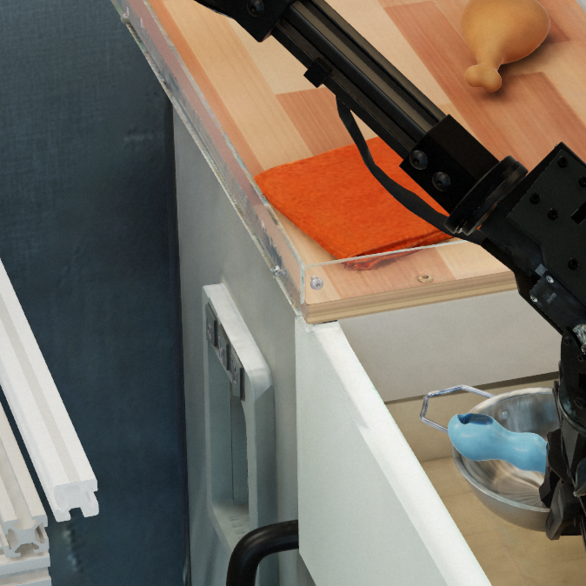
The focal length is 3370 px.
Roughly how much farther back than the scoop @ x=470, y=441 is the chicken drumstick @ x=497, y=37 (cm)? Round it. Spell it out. Twenty-seven centimetres.
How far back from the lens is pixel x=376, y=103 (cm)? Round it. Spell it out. One hundred forty-four centimetres.
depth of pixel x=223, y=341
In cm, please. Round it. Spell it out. One hundred eighty-seven centimetres.
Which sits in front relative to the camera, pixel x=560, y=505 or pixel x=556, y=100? Pixel x=560, y=505.
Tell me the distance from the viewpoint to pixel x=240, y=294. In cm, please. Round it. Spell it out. One hundred eighty-eight centimetres.
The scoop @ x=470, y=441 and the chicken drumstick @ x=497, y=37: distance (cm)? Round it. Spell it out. Thirty-four centimetres.
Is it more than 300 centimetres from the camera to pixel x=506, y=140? No.
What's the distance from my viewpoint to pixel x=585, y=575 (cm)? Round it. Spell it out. One hundred sixty-four centimetres.
